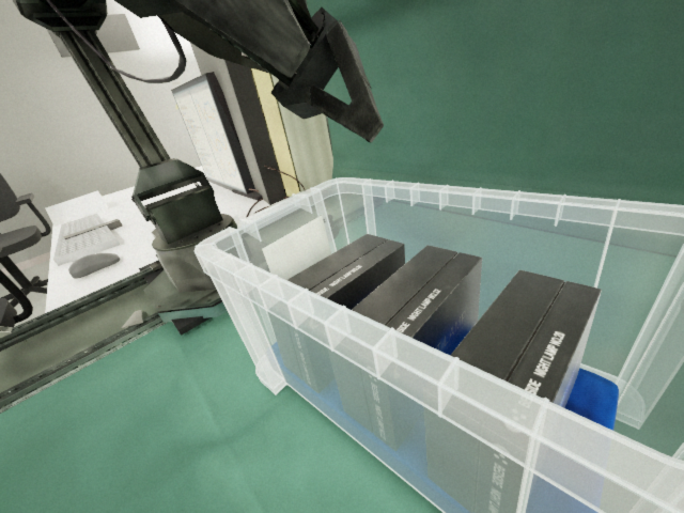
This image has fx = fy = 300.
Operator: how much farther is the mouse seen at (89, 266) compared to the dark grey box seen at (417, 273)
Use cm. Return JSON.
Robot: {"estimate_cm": 42.2}
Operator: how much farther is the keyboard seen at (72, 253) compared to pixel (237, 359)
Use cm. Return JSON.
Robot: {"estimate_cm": 41.1}
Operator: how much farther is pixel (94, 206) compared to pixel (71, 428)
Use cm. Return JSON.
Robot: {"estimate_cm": 85.7}
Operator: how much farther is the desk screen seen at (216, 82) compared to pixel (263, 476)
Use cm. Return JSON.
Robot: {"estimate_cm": 59.2}
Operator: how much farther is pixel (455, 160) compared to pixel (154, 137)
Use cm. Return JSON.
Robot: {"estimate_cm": 8.4}
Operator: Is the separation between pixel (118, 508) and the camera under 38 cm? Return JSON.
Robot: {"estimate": true}
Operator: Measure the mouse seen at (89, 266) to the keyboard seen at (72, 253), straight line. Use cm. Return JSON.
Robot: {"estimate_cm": 16.1}
